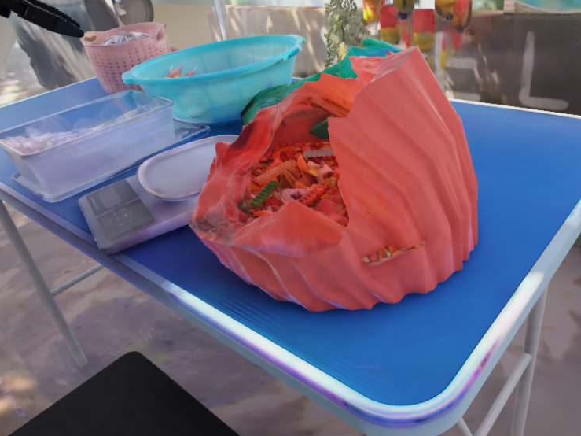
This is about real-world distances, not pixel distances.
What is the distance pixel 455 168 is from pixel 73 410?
80.0 centimetres

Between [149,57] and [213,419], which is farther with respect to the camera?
[149,57]

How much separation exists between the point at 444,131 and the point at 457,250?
11.1cm

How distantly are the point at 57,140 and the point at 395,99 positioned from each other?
1.937 feet

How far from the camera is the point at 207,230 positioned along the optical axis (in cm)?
47.9

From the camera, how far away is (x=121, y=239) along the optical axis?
56.2 centimetres

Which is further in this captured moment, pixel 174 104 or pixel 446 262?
pixel 174 104

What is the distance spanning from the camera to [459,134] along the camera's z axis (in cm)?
42.5

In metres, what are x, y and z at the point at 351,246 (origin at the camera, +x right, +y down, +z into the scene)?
(0.048, 0.023, 0.384)

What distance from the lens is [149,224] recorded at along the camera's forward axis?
577 mm

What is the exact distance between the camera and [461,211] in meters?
0.422

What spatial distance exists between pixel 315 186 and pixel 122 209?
0.257m

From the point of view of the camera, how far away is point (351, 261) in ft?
1.271

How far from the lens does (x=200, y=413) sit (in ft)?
2.741

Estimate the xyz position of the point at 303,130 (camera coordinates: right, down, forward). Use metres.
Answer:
(0.018, -0.117, 0.651)

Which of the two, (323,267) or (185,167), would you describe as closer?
(323,267)

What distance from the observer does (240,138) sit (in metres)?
0.609
